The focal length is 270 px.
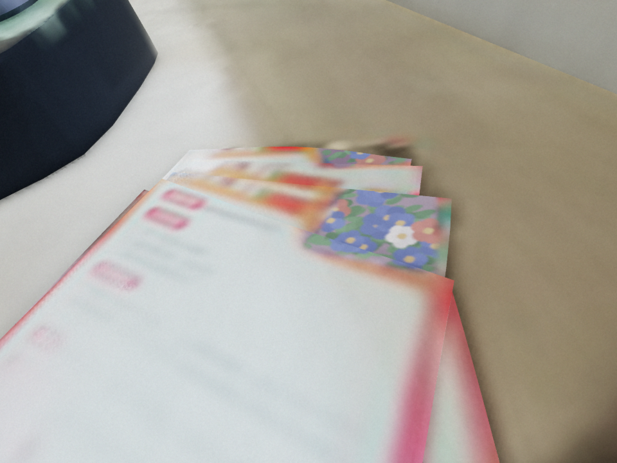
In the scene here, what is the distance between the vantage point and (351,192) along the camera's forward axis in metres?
0.119

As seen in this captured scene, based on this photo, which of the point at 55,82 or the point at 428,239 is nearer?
the point at 428,239

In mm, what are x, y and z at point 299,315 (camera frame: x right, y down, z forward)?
(-3, 28, 88)

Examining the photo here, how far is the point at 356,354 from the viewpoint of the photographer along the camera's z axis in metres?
0.079

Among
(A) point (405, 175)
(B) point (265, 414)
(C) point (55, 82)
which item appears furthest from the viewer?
(C) point (55, 82)

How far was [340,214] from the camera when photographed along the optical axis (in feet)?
0.372

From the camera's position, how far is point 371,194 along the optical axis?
117 millimetres

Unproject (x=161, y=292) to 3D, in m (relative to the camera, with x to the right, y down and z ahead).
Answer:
(-0.055, 0.023, 0.099)

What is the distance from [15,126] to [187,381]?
0.174 metres

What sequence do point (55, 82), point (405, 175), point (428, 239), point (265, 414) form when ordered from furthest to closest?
point (55, 82), point (405, 175), point (428, 239), point (265, 414)

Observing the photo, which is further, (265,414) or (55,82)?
(55,82)

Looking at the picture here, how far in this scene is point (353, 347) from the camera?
80 millimetres

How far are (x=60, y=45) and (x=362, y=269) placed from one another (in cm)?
21.7

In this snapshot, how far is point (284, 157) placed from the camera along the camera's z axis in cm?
14.4

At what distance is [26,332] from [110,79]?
0.592ft

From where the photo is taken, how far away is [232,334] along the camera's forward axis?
0.087 m

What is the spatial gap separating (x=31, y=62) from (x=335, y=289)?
201 mm

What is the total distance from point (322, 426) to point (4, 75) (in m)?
0.214

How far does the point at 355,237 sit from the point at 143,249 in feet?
0.293

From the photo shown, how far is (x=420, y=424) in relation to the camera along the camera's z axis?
6.8 cm

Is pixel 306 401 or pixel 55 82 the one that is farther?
pixel 55 82

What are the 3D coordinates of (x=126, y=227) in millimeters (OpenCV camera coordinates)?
(-83, -2, 121)

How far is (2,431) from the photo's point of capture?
0.079 metres
